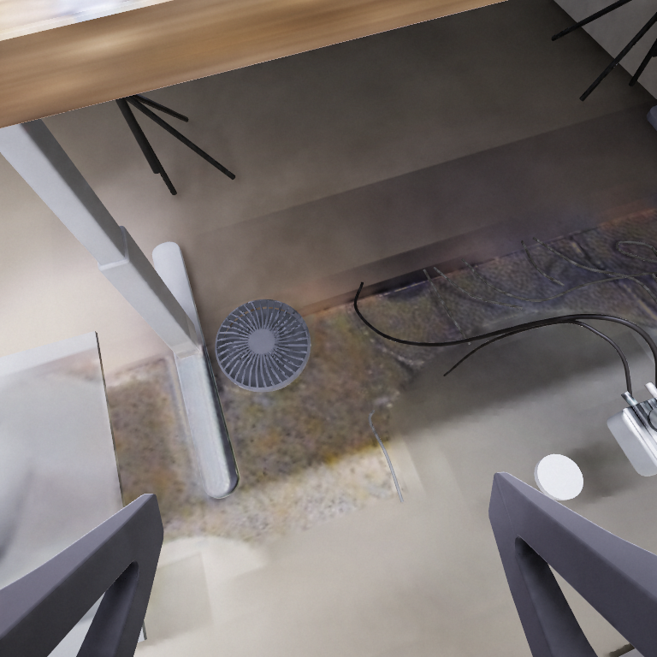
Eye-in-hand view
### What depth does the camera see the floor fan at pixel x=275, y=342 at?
945mm

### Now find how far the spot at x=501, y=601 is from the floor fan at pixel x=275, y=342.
642mm

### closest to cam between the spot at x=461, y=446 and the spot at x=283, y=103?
The spot at x=461, y=446

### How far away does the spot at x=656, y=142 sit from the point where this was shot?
1260mm

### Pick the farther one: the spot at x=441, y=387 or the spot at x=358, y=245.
The spot at x=358, y=245

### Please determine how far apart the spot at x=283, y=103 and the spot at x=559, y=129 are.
855mm

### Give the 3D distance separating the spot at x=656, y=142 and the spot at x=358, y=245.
924mm

